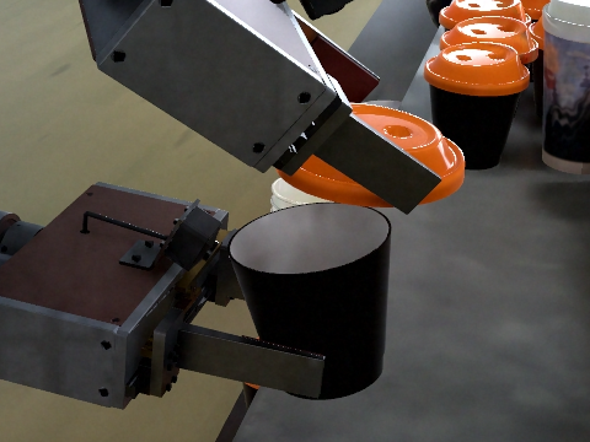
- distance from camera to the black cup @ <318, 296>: 592 millimeters.
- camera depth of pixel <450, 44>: 1139 millimeters.
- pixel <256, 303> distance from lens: 610 millimeters.
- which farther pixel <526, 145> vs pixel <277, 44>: Pixel <526, 145>.
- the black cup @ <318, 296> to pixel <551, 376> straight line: 251 millimeters.
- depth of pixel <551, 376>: 785 millimeters.
